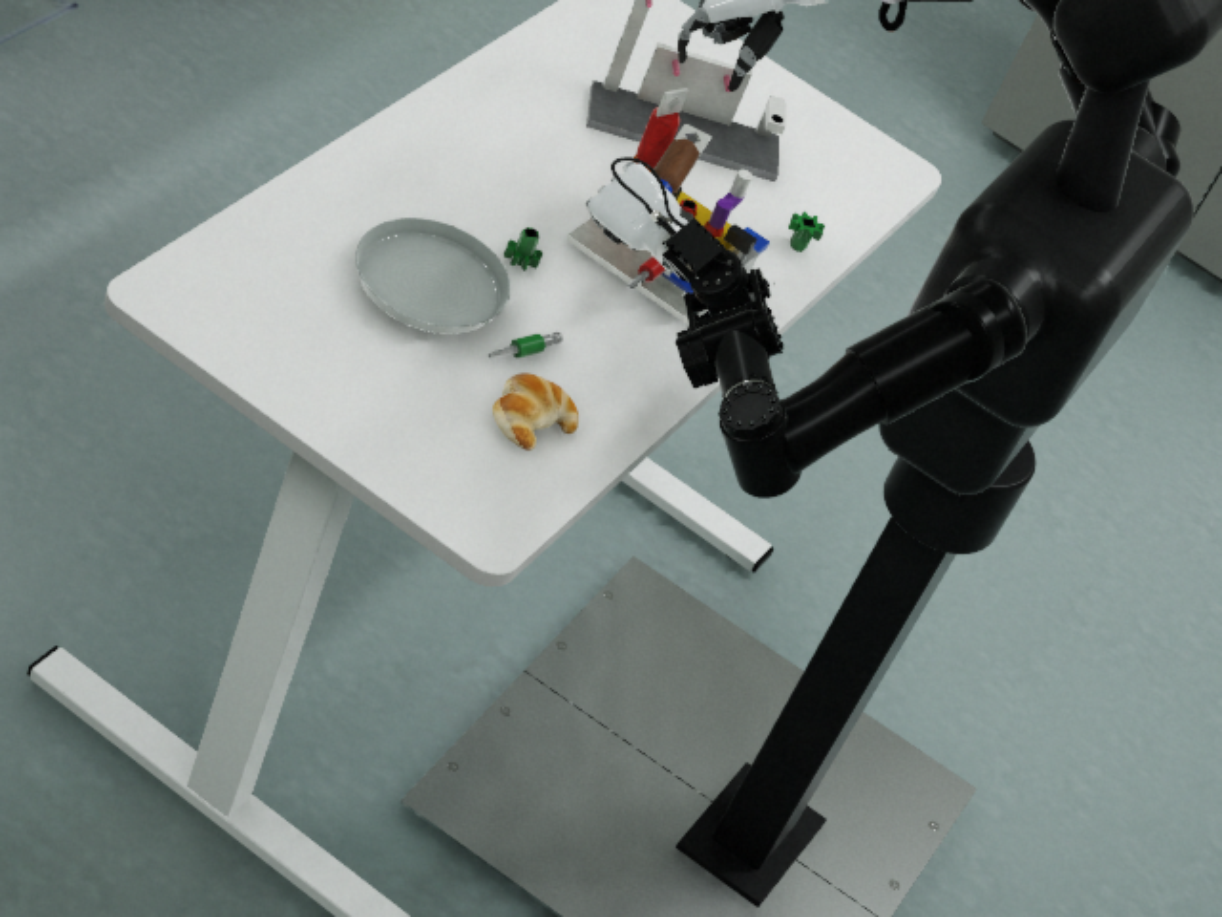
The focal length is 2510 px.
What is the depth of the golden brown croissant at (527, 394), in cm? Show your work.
True size ≈ 6.8 cm
Opposite edges: (519, 373), (542, 429)
Apparent size = √((542 − 519)² + (429 − 373)²) = 61 px
Depth = focal length × true size / apparent size = 2510 × 6.8 / 61 = 279.8 cm
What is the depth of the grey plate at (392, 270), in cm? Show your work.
True size ≈ 18.6 cm
Opposite edges: (360, 240), (501, 311)
Apparent size = √((501 − 360)² + (311 − 240)²) = 158 px
Depth = focal length × true size / apparent size = 2510 × 18.6 / 158 = 295.5 cm
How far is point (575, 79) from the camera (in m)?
3.356
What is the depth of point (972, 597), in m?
4.008
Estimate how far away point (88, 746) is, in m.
3.279
